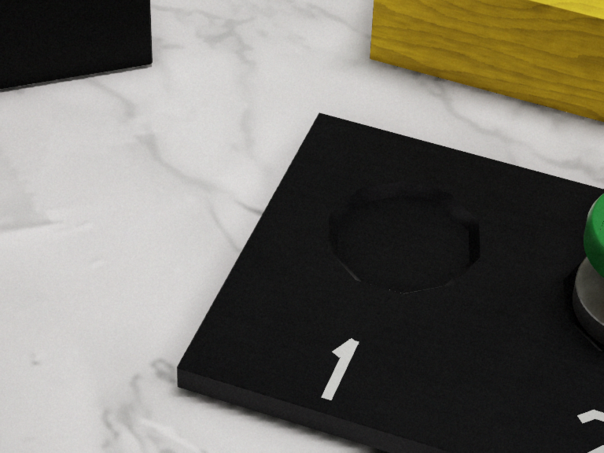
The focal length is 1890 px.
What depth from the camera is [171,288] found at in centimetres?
44.8

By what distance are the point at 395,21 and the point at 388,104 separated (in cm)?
2.2

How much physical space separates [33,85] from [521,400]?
0.535ft

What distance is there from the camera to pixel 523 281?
0.44 m

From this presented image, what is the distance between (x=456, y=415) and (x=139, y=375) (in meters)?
0.07

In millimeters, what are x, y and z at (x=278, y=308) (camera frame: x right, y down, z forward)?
(-5, 19, 432)

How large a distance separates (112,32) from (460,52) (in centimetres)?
9.1

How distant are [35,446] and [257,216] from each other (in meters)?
0.09

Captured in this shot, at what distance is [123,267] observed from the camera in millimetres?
452

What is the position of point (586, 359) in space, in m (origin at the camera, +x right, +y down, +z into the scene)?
(0.064, 0.030, 0.424)

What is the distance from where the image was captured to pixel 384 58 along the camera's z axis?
0.51 m

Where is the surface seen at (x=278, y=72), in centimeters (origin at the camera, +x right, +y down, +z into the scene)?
(-0.6, -4.1, 50.4)

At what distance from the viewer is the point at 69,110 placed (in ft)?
1.61

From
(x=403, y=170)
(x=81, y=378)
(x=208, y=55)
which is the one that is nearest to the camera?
(x=81, y=378)

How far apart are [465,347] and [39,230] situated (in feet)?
0.36

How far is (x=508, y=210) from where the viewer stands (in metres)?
0.46

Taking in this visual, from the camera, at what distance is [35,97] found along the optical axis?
494 millimetres

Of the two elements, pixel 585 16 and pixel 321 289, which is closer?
pixel 321 289

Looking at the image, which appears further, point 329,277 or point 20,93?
point 20,93

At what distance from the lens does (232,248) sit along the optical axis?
0.46m

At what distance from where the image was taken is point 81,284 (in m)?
0.45

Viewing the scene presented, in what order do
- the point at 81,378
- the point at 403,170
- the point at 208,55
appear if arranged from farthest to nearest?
the point at 208,55 > the point at 403,170 > the point at 81,378

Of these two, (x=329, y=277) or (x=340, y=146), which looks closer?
(x=329, y=277)
